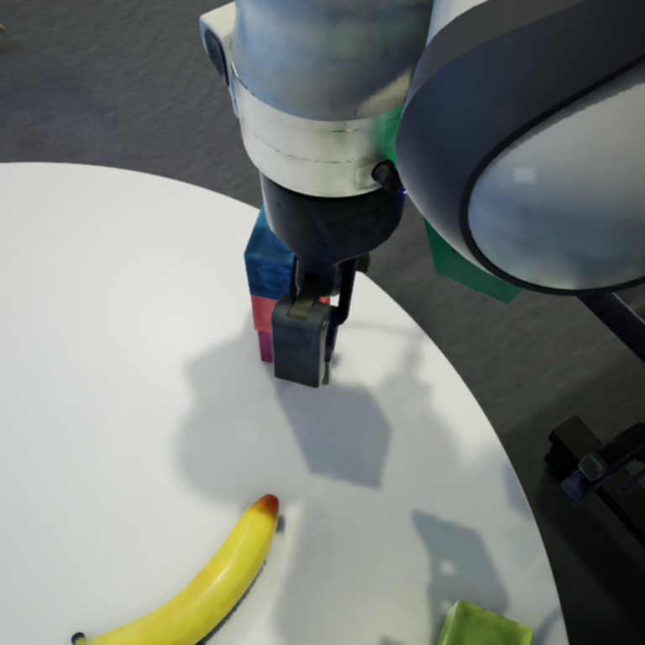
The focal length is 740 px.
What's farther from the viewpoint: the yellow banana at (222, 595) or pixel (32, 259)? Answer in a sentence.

In terms of distance to the camera, between the yellow banana at (222, 595) and pixel (32, 259) the larger belongs to pixel (32, 259).

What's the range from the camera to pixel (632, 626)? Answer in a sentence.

Relative to the camera, pixel (632, 626) sits at a depth of 125.2 cm.

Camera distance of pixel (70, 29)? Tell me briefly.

Pixel (70, 29) sits 209.7 cm from the camera.

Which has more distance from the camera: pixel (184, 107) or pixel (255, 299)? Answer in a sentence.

Of pixel (255, 299) and pixel (184, 107), the one farther from the camera is pixel (184, 107).

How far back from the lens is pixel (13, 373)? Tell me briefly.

The distance from the camera to pixel (13, 373) is 67.2 cm.

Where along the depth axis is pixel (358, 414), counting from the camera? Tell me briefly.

The picture puts pixel (358, 414) at a depth of 65.1 cm.

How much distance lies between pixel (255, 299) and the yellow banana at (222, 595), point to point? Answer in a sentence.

The vector from pixel (255, 299) to the yellow banana at (222, 595) has a length of 22.5 cm.

